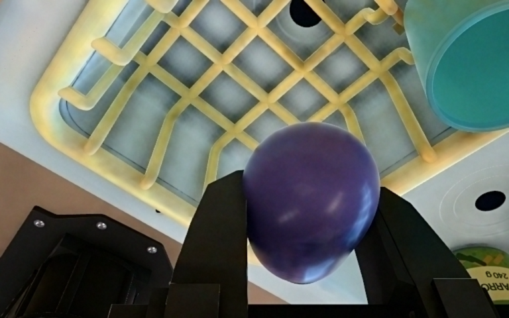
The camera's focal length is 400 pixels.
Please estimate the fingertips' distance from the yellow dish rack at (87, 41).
about 8.6 cm

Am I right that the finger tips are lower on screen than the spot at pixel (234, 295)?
no

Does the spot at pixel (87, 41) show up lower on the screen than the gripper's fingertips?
no

